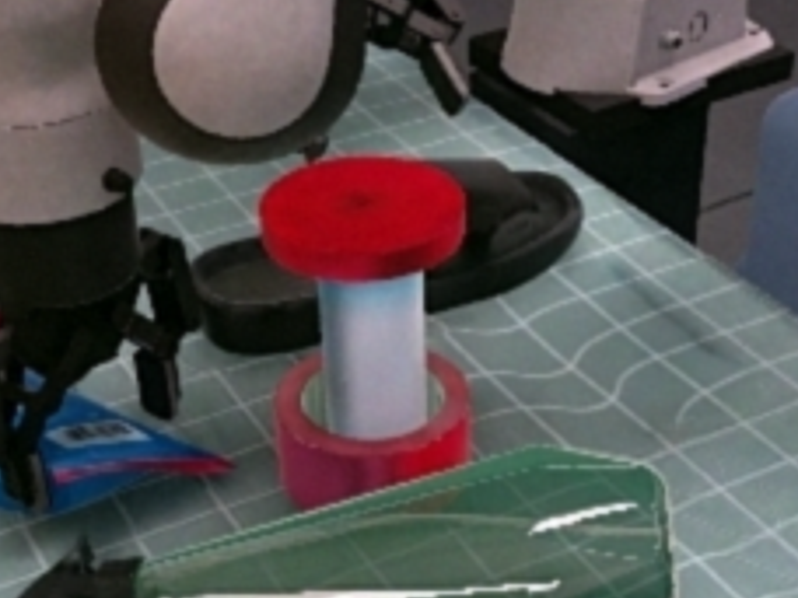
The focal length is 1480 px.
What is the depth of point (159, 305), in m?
0.787
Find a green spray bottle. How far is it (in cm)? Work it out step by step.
Location: (386, 564)
Opposite edges: (158, 557), (675, 557)
Size in the image = 675 − 158 = 517 px
Physical size ≈ 23.6 cm
Distance = focal length × physical size ÷ size in the image = 1480 × 23.6 ÷ 517 = 67.6 cm
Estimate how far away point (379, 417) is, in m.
0.743
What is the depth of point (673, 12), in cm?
113.0
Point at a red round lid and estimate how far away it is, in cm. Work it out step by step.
Location: (344, 201)
Opposite edges: (259, 220), (465, 220)
Size in the image = 465 − 259 = 206 px
Physical size ≈ 9.5 cm
Distance = focal length × physical size ÷ size in the image = 1480 × 9.5 ÷ 206 = 68.3 cm
